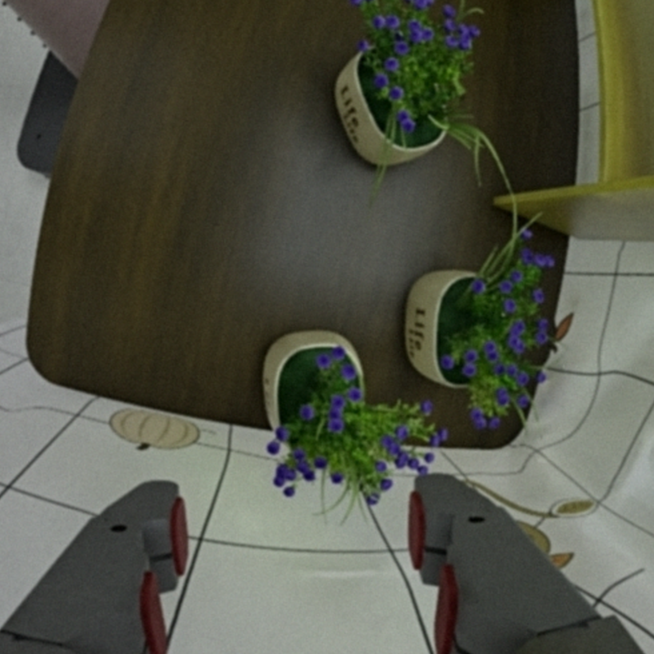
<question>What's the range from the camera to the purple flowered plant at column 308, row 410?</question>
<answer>263 millimeters</answer>
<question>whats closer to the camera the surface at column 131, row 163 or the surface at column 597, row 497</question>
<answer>the surface at column 597, row 497</answer>
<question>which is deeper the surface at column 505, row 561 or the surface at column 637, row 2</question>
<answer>the surface at column 637, row 2</answer>
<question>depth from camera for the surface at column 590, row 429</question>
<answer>374 millimeters</answer>
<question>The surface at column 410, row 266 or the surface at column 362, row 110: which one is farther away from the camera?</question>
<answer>the surface at column 410, row 266</answer>
